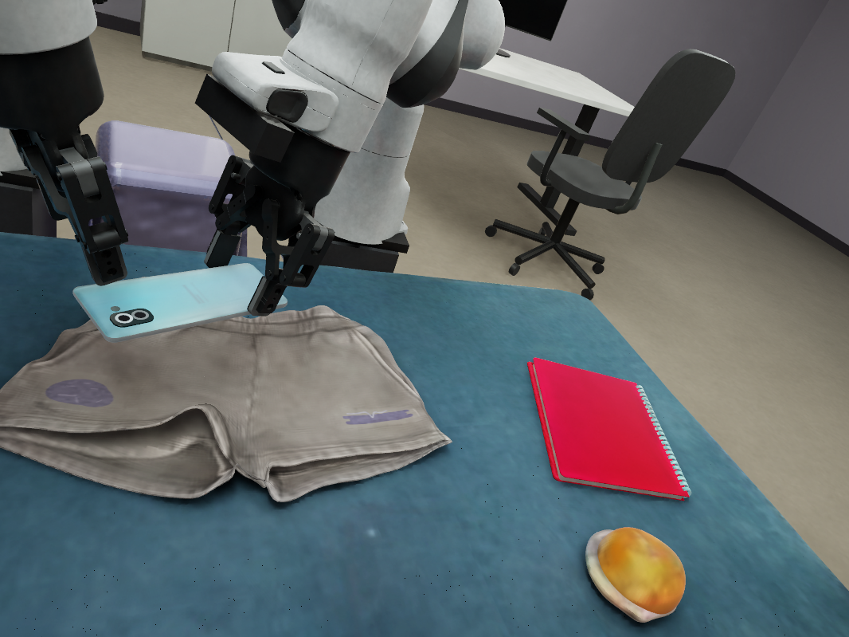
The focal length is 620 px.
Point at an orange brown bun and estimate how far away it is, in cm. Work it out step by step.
Location: (645, 594)
Edge pixels: (611, 602), (658, 539)
Size in the image = √((658 − 611)² + (602 − 539)²) = 79 px
Physical size ≈ 7.4 cm
Depth = focal length × physical size ÷ size in the image = 620 × 7.4 ÷ 79 = 58.1 cm
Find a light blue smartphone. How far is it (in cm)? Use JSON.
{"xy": [207, 298], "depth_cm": 54.4}
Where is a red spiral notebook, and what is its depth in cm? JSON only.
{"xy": [591, 419], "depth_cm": 77.2}
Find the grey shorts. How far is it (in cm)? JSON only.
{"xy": [294, 421], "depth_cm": 60.2}
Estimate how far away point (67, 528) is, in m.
0.453
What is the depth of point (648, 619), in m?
0.547
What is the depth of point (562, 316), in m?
1.003
